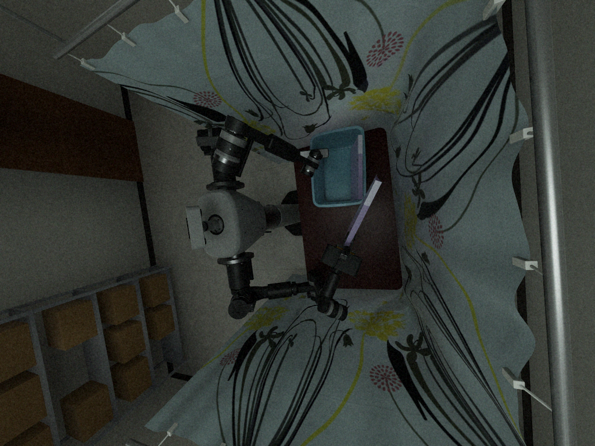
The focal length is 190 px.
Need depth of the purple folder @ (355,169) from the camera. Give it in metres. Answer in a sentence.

The purple folder @ (355,169) has a depth from the camera of 1.044 meters.

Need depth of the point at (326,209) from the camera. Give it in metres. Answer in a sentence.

The point at (326,209) has a depth from the camera of 1.275 meters.

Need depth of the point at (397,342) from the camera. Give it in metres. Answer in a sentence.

The point at (397,342) has a depth from the camera of 0.727 meters.

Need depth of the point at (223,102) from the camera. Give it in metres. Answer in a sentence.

The point at (223,102) has a depth from the camera of 0.730 meters.

